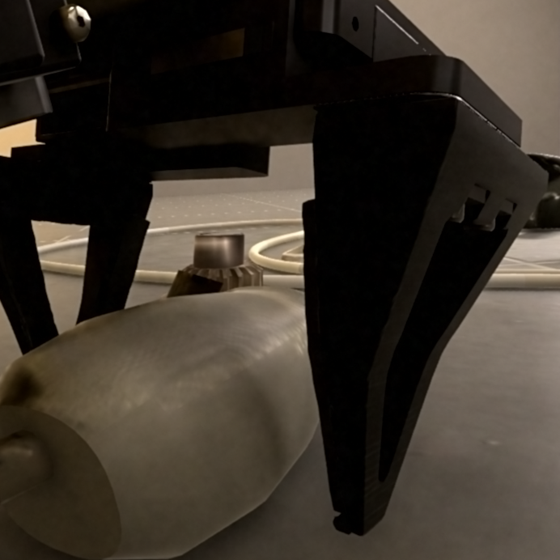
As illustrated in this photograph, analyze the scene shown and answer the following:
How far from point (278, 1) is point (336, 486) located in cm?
8.8

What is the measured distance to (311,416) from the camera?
14.4cm

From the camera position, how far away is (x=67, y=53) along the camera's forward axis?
0.07 metres

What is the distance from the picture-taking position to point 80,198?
171 mm

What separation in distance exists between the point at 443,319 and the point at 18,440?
8.7 centimetres

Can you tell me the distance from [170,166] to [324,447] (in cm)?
9.5

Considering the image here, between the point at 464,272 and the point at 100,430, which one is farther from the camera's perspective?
the point at 464,272

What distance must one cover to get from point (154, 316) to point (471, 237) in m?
0.07

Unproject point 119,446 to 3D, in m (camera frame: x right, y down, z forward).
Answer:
(-0.028, 0.029, 0.099)

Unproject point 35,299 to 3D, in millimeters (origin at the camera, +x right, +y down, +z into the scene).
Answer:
(-69, 5, 155)

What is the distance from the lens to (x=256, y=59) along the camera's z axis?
94 millimetres

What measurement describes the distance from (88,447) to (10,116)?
5.7 cm

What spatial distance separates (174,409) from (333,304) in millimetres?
35

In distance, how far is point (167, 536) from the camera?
106 millimetres

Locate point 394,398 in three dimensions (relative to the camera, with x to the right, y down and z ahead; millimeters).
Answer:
(22, 24, 125)

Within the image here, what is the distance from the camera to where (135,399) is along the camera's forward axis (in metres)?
0.10

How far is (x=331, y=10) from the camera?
9.2 cm

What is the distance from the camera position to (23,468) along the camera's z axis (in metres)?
0.10

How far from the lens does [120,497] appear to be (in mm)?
99
